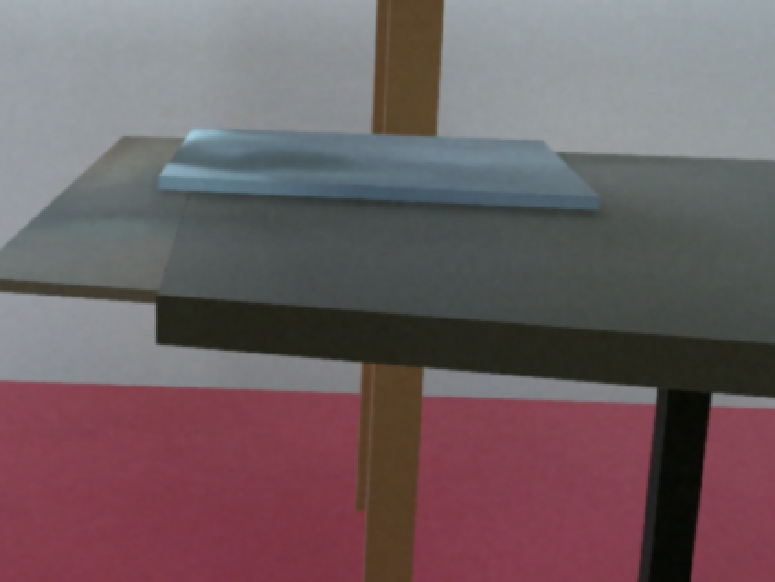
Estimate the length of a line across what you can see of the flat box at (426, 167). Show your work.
Physical size ≈ 23.3 cm
Opposite edges: (172, 156), (578, 175)
Size in pixels = √((578 − 172)² + (175 − 156)²) = 406 px
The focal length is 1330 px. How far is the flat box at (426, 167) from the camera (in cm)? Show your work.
Depth = focal length × physical size / size in pixels = 1330 × 23.3 / 406 = 76.3 cm
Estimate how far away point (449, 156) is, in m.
0.81
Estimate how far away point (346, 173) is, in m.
0.73
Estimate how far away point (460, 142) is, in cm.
88.4
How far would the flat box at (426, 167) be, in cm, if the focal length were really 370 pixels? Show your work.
Depth = focal length × physical size / size in pixels = 370 × 23.3 / 406 = 21.2 cm
